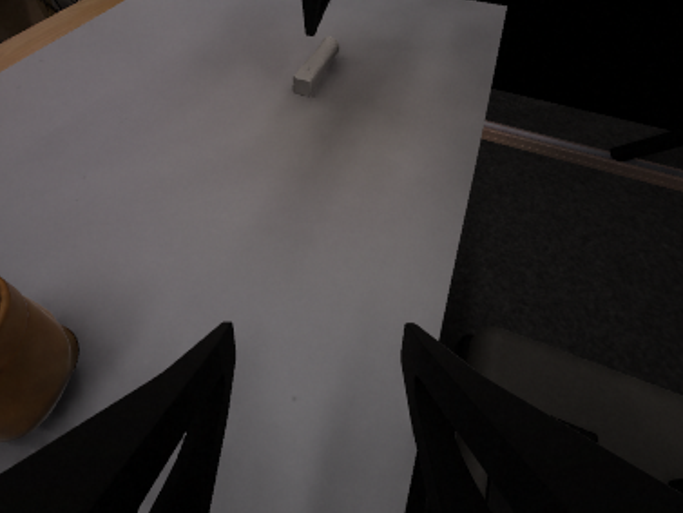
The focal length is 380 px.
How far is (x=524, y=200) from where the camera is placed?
3.909ft

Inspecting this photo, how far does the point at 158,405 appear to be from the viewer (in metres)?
0.067

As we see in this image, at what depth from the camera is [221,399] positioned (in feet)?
0.333

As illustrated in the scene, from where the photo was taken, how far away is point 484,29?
0.489m

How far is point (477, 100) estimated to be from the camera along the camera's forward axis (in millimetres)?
399

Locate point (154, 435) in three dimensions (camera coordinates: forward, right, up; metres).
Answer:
(0.062, -0.030, -0.028)

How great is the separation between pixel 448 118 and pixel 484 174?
93.4 cm

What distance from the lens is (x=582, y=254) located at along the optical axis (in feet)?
3.604

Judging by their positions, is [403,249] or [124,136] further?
[124,136]

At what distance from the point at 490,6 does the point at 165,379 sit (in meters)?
0.643

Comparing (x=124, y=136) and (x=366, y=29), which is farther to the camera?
(x=366, y=29)

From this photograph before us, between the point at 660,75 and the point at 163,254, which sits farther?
the point at 660,75

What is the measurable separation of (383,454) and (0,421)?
18.8cm

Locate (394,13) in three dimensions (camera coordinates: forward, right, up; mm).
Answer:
(500, 70, 334)

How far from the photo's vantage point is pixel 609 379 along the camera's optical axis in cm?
70.9

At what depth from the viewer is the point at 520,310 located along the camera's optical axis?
98.5cm

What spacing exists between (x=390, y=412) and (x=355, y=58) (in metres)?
0.377

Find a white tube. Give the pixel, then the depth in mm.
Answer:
(312, 77), 368 mm
